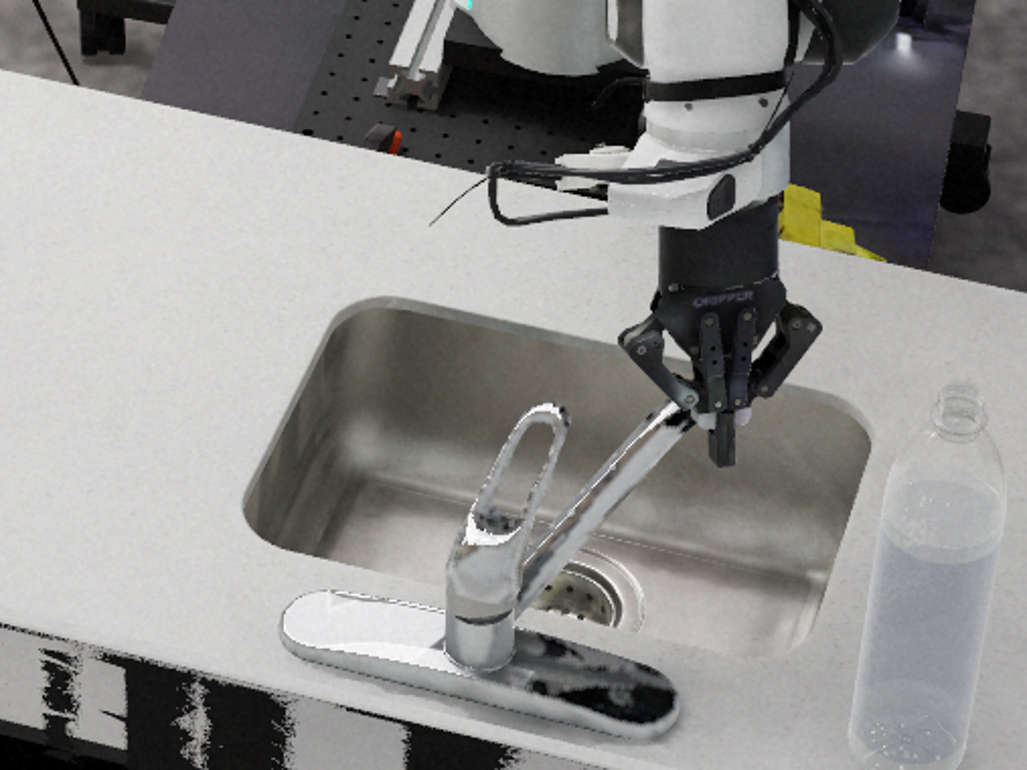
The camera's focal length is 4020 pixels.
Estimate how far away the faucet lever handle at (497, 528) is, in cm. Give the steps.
Actual span: about 14.0 cm
Edge pixels: (470, 619), (535, 403)
Apparent span = sqrt((535 - 470)^2 + (619 - 403)^2) = 226 px
Distance from the camera = focal length * actual span / apparent span = 4020 * 14.0 / 226 = 249.0 cm
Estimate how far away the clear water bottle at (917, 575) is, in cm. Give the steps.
Actual span: about 7.1 cm
Edge pixels: (873, 569), (994, 587)
Apparent span = sqrt((994 - 873)^2 + (587 - 569)^2) = 122 px
Distance from the camera = focal length * actual span / apparent span = 4020 * 7.1 / 122 = 234.0 cm
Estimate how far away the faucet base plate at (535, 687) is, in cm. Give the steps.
Actual span: about 25.6 cm
Edge pixels: (281, 612), (678, 708)
Apparent span = sqrt((678 - 281)^2 + (708 - 612)^2) = 408 px
Distance from the camera = focal length * actual span / apparent span = 4020 * 25.6 / 408 = 252.2 cm
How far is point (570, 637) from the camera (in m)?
2.53
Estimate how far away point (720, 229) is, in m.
2.40
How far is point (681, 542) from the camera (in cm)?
281.7
